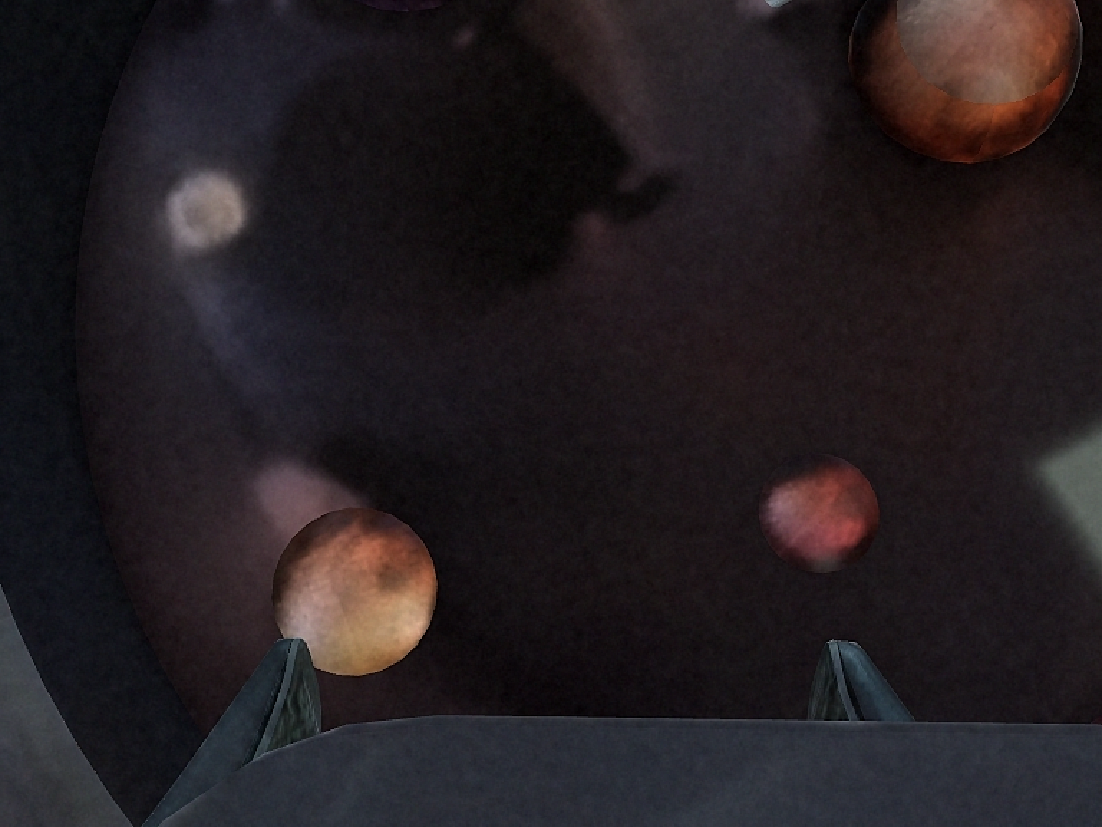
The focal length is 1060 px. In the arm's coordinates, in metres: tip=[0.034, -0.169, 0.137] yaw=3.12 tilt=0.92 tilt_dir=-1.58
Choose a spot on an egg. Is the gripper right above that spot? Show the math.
Egg: pixel (342, 613)
Where the gripper would land: (564, 652)
Offset right in the image: about -0.042 m
Offset up in the image: about 0.007 m
Image right, in the arm's axes = (cos(yaw), sin(yaw)) = (cos(3.12), sin(3.12)) = (-1.000, 0.022)
Image up, in the arm's axes = (-sin(yaw), cos(yaw)) = (-0.022, -1.000)
Move = offset right * image right + offset up * image up = -0.042 * (-1.000, 0.022) + 0.007 * (-0.022, -1.000) = (0.042, -0.008) m
Goal = tip + move = (0.034, -0.169) + (0.042, -0.008) = (0.076, -0.177) m
Distance to move = sqrt(0.042^2 + (-0.008)^2) = 0.043 m
Lined up (within 0.02 m)? 0.043 >= 0.02, so no
